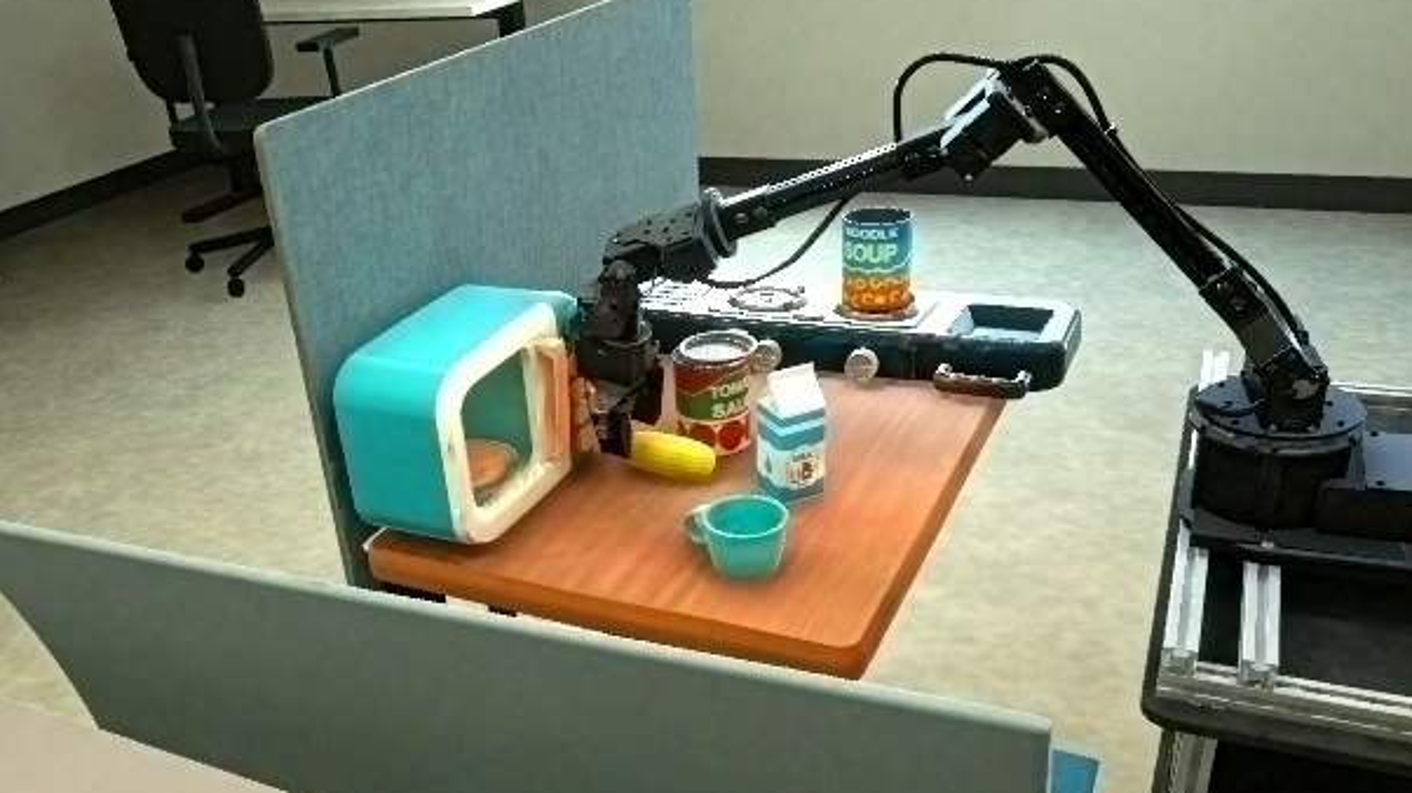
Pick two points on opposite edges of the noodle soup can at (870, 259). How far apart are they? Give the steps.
True span ≈ 6.1 cm
Opposite edges: (842, 259), (910, 259)
Span in the image = 910 − 842 = 68 px
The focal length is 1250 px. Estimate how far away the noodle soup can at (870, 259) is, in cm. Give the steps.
Depth = focal length × true span ÷ span in the image = 1250 × 6.1 ÷ 68 = 112.1 cm
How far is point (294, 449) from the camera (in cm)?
274.2
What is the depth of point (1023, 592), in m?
2.001
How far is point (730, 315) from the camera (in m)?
1.207
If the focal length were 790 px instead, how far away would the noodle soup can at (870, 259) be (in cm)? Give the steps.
Depth = focal length × true span ÷ span in the image = 790 × 6.1 ÷ 68 = 70.9 cm
